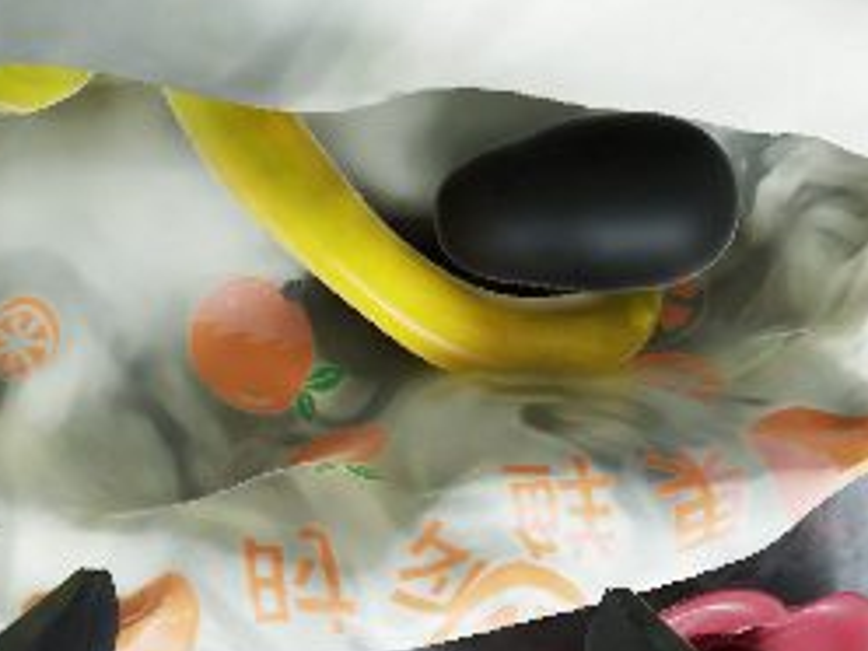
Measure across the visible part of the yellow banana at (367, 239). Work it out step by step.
True span ≈ 13.7 cm
Edges: (206, 163), (626, 362)
Apparent span = √((626 - 206)² + (362 - 163)²) = 465 px
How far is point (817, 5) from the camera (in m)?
0.083
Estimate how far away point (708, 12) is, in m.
0.087
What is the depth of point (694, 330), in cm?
20.0
